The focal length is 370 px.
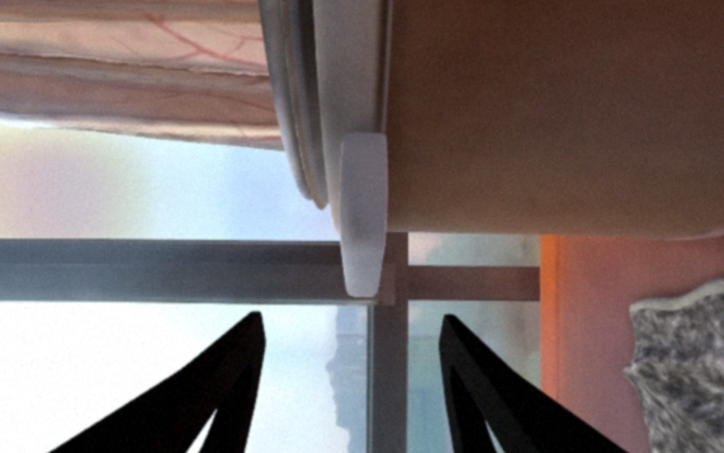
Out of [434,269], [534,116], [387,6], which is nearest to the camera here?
[387,6]

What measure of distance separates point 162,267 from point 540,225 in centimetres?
59.2

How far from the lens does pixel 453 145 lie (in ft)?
0.411

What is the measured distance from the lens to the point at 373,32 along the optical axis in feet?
0.326

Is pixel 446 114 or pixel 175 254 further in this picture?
pixel 175 254

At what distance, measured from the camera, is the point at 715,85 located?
0.109 m

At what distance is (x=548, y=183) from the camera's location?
0.140m

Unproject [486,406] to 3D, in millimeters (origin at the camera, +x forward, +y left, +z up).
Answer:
(75, -26, -38)

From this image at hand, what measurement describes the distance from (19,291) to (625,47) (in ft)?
2.696

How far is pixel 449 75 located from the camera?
109 mm

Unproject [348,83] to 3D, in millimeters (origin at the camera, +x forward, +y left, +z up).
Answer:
(108, 4, 42)

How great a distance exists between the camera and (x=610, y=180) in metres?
0.138

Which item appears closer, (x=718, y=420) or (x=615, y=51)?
(x=615, y=51)

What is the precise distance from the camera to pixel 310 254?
602mm

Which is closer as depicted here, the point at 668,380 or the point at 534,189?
the point at 534,189

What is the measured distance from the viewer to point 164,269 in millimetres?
598

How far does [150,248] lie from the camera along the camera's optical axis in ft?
2.011

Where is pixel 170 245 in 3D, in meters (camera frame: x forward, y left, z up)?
(0.612, 0.317, -0.032)

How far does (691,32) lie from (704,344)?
0.184m

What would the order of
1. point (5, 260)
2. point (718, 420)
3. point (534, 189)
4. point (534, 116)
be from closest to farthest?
point (534, 116)
point (534, 189)
point (718, 420)
point (5, 260)

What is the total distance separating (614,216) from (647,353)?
139 millimetres
